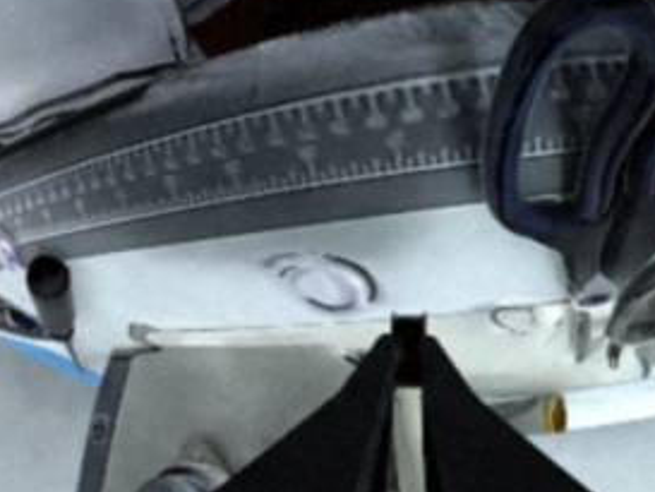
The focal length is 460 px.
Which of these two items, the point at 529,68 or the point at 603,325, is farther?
the point at 603,325

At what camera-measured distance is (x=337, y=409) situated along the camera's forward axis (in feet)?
0.234

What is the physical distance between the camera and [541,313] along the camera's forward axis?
0.187 metres

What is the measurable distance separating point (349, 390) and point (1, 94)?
1.132ft

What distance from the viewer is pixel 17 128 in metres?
0.303

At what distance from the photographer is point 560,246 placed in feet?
0.387

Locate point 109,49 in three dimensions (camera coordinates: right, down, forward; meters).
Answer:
(-0.140, -0.118, 0.250)

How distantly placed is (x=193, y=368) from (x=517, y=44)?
0.246 m

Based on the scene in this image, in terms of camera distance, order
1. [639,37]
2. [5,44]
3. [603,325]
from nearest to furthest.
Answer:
[639,37] → [603,325] → [5,44]

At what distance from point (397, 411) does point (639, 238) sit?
0.160 meters

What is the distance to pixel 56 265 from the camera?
0.183 metres

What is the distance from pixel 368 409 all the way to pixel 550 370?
0.241 m

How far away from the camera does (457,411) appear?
68mm

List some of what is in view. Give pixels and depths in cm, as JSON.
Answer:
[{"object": "large grey scissors", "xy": [646, 337], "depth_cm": 17.7}]

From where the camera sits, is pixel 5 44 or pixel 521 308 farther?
pixel 5 44

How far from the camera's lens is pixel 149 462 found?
235 mm

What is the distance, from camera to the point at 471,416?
0.066m

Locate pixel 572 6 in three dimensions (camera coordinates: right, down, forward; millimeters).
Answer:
(39, -41, 62)
